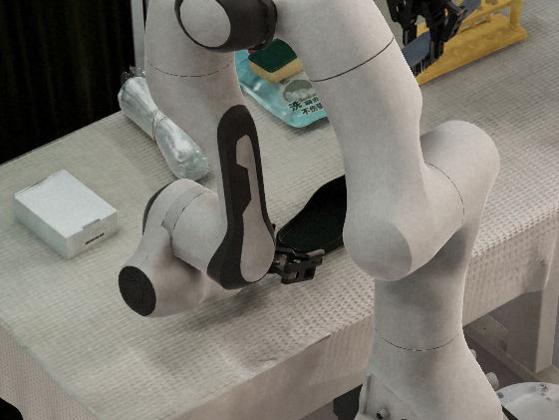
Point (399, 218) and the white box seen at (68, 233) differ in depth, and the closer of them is point (399, 218).
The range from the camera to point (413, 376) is 2.4 meters.
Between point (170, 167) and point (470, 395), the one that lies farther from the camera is point (170, 167).
